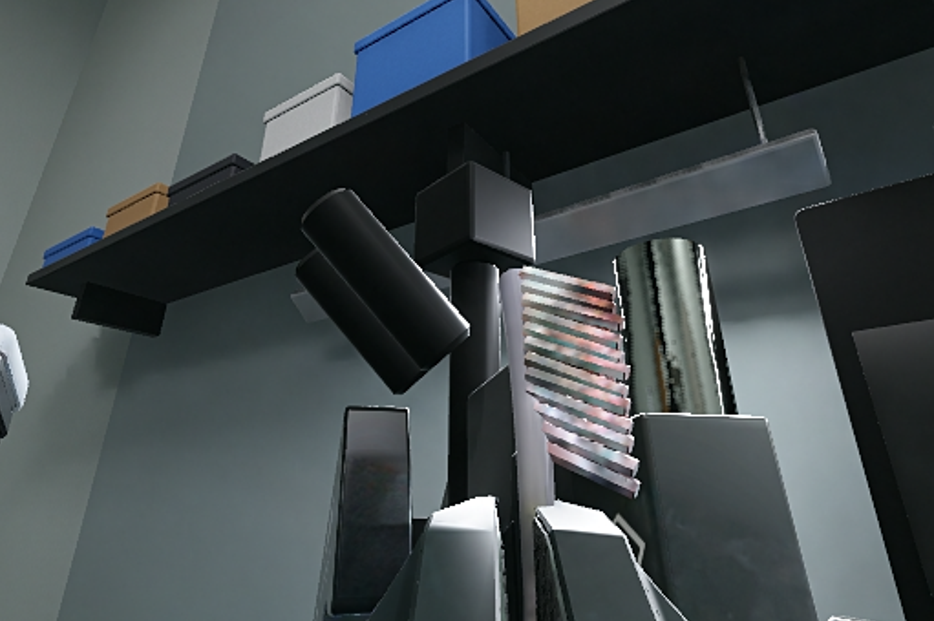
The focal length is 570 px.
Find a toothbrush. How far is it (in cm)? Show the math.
Pixel: (567, 395)
Edge pixels: (517, 473), (637, 466)
Size in the image = √((637 - 517)² + (473 - 466)²) = 120 px
True size ≈ 1.5 cm
Distance from the camera = focal length · true size / size in the image = 570 · 1.5 / 120 = 7.1 cm
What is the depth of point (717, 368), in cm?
17.9
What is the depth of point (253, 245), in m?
0.813
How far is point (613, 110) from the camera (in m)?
0.550
